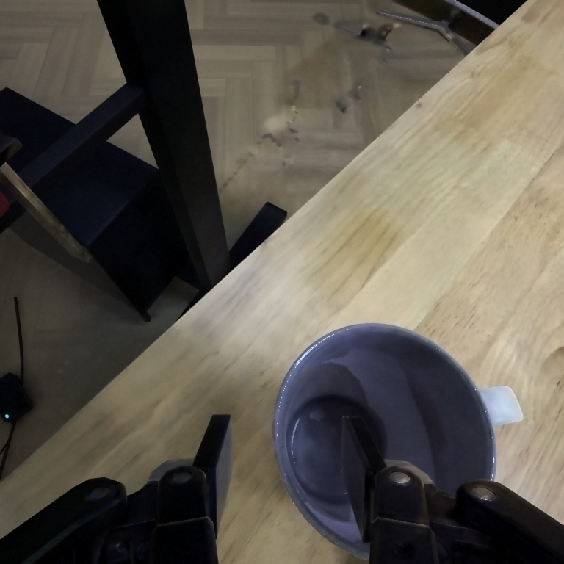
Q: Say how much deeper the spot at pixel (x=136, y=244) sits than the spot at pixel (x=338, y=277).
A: 440mm
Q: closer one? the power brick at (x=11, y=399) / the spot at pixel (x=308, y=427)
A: The spot at pixel (x=308, y=427)
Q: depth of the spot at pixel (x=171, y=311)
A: 1017mm
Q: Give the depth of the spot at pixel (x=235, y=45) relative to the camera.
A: 1483mm
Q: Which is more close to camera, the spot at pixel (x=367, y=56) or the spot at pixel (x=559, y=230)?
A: The spot at pixel (x=559, y=230)
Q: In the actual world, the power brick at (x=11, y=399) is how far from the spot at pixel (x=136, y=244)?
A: 481mm
